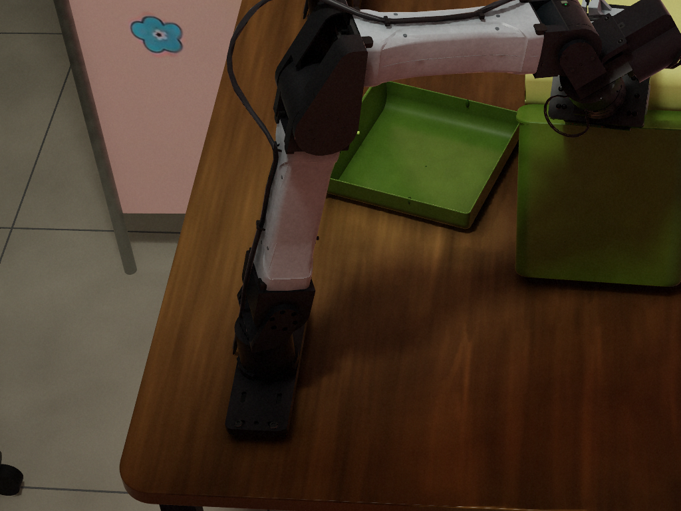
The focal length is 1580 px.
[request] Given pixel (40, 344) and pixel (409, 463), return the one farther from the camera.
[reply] Pixel (40, 344).
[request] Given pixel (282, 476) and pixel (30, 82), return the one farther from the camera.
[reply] Pixel (30, 82).
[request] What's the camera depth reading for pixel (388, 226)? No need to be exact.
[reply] 6 feet.
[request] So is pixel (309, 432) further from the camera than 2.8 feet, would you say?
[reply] Yes.
